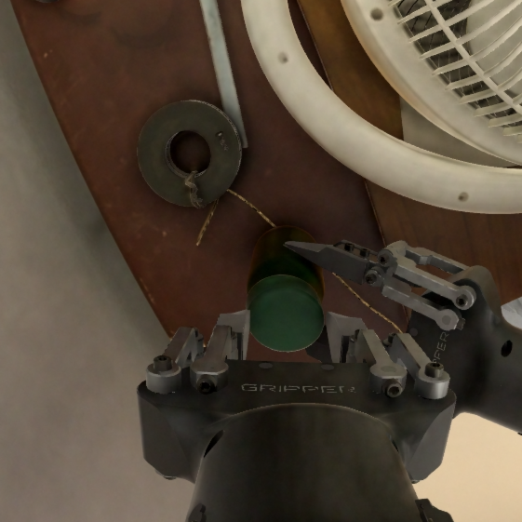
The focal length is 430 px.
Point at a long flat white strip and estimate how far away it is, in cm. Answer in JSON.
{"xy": [225, 95], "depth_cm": 27.8}
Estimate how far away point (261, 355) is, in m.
0.338
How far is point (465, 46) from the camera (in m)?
0.247
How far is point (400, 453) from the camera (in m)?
0.092
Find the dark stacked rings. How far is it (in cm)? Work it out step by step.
Position in the image: (193, 113)
Endpoints: (156, 111), (223, 193)
Span in pixels = sqrt((223 - 156)^2 + (193 - 111)^2) = 106 px
Physical span: about 6.9 cm
Distance = focal length * physical span / span in pixels = 430 * 6.9 / 106 = 28.0 cm
